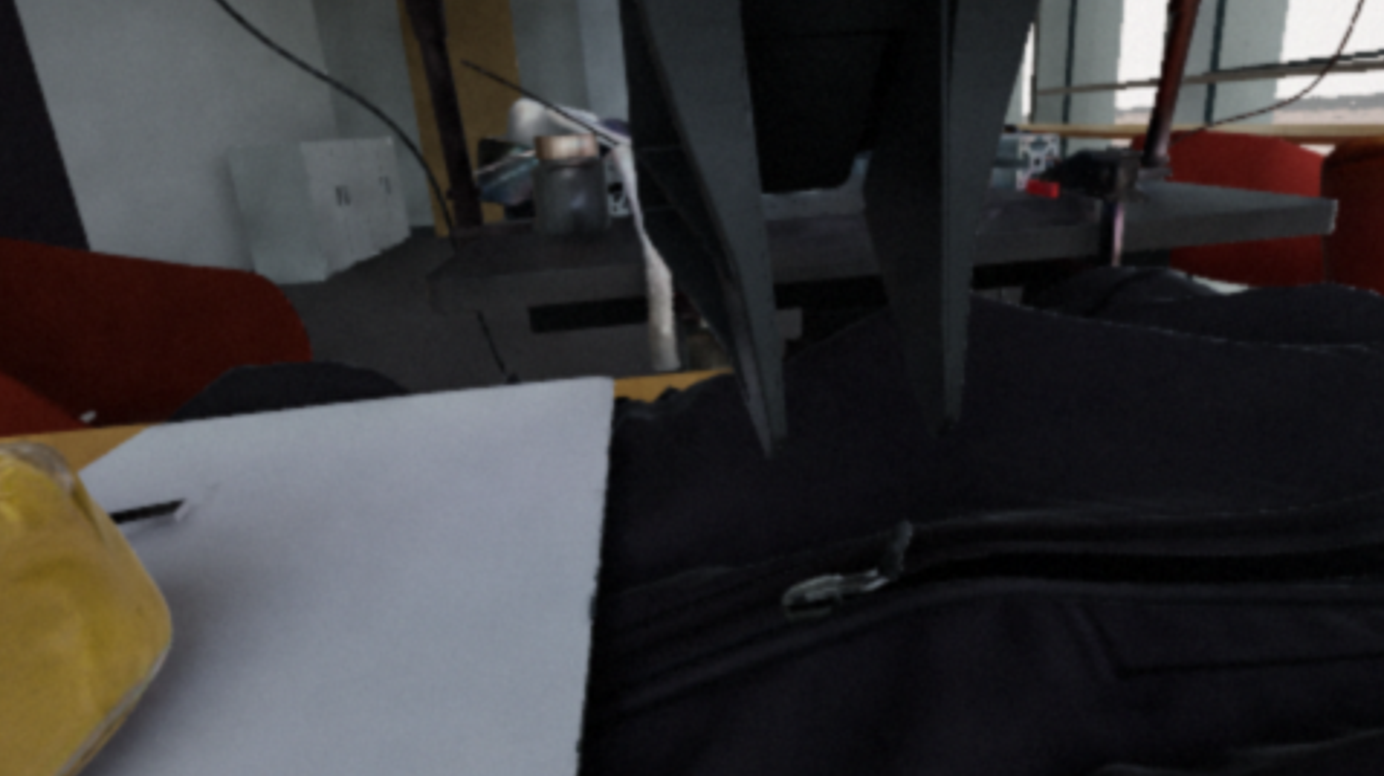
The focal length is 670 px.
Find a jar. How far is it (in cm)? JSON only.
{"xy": [583, 178], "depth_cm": 49.9}
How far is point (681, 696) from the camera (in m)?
0.143
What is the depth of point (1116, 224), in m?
0.408
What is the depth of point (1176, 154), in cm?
168.7
